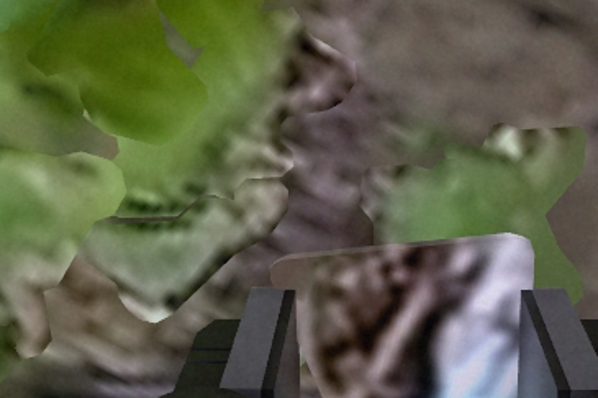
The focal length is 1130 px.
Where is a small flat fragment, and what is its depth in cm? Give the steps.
Pixel: (426, 367)
Endpoints: (305, 359), (519, 338)
Apparent span = √((519 − 305)² + (359 − 338)²) = 215 px
Real span ≈ 3.2 cm
Distance from the camera = focal length × real span ÷ apparent span = 1130 × 3.2 ÷ 215 = 16.8 cm
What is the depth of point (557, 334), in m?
0.149
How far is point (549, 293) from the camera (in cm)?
16.4
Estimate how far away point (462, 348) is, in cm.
16.5
